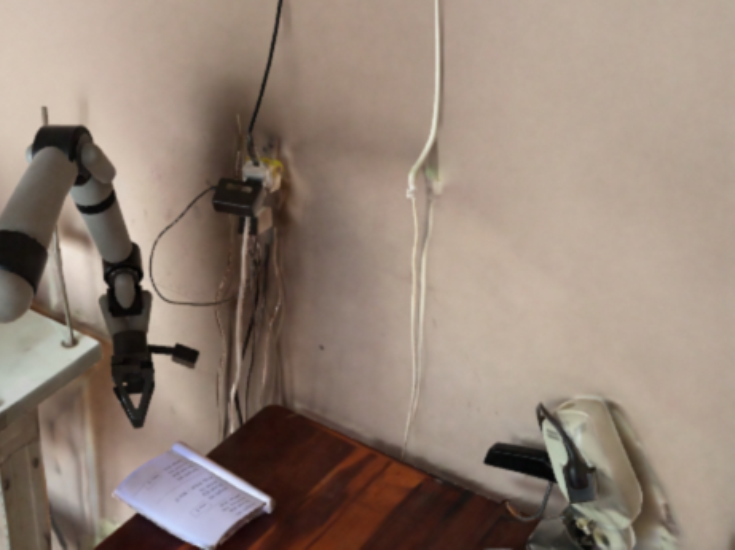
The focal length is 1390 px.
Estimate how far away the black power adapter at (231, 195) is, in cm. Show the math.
Physical span ≈ 7.6 cm
Opposite edges: (214, 193), (262, 200)
Apparent span = sqrt((262 - 214)^2 + (200 - 193)^2) = 49 px
Distance from the camera = focal length * physical span / apparent span = 1390 * 7.6 / 49 = 215.6 cm
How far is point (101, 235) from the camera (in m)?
2.14
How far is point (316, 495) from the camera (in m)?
2.19
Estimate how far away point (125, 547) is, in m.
2.09
